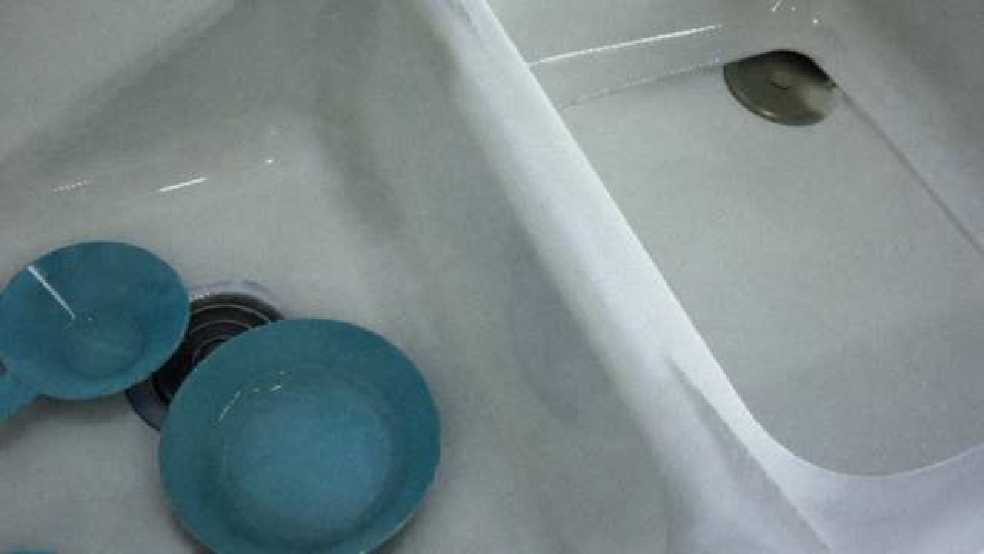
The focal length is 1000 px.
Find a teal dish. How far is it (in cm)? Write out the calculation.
Pixel: (319, 414)
Opposite edges: (159, 435), (441, 435)
Apparent size = 441 - 159 = 282 px
True size ≈ 14.6 cm
Distance = focal length * true size / apparent size = 1000 * 14.6 / 282 = 51.8 cm
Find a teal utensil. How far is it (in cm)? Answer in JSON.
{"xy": [77, 314], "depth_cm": 57.8}
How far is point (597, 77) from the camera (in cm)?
73.2
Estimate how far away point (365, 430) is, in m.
0.560
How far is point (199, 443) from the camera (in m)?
0.538
